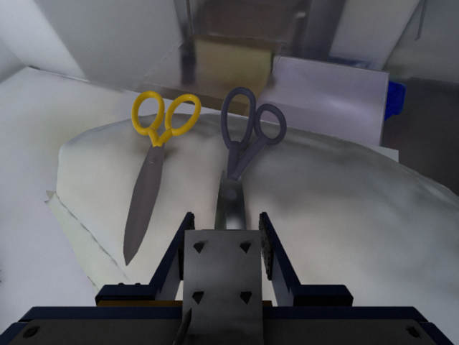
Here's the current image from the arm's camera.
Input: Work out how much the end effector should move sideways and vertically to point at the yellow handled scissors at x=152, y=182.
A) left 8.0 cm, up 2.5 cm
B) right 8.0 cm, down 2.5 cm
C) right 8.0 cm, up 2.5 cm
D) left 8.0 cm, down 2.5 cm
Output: A) left 8.0 cm, up 2.5 cm
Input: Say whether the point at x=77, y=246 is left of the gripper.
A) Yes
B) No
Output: A) Yes
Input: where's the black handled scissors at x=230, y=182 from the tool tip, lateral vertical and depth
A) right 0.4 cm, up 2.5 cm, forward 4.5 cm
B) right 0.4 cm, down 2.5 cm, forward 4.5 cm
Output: A) right 0.4 cm, up 2.5 cm, forward 4.5 cm
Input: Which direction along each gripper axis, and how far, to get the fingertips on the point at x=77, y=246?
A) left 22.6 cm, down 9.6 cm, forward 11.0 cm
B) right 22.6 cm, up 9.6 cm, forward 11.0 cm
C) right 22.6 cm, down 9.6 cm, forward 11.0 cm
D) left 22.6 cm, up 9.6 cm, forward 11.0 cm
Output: A) left 22.6 cm, down 9.6 cm, forward 11.0 cm
